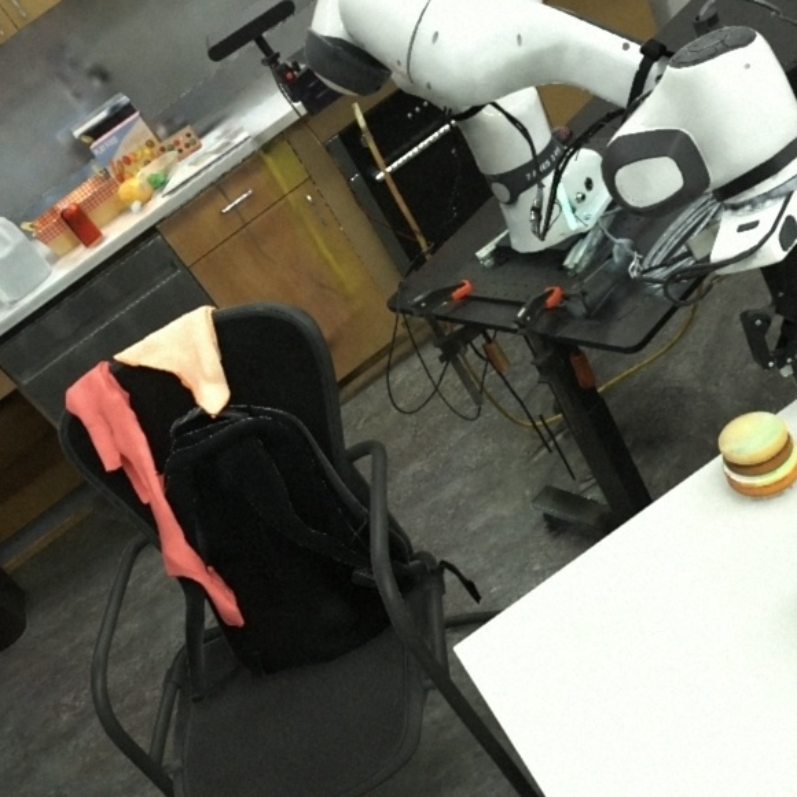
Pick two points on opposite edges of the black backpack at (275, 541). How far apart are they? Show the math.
Actual size ≈ 46.3 cm
Edges: (259, 406), (291, 668)
Size in pixels = √((291 − 259)² + (668 − 406)²) = 264 px
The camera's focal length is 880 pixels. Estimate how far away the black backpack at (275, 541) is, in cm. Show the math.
Distance = focal length × actual size ÷ size in pixels = 880 × 46.3 ÷ 264 = 154.3 cm
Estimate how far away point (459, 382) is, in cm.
275.7
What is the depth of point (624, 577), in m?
0.889
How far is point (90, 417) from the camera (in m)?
1.520
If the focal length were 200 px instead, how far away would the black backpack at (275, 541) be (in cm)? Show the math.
Distance = focal length × actual size ÷ size in pixels = 200 × 46.3 ÷ 264 = 35.1 cm
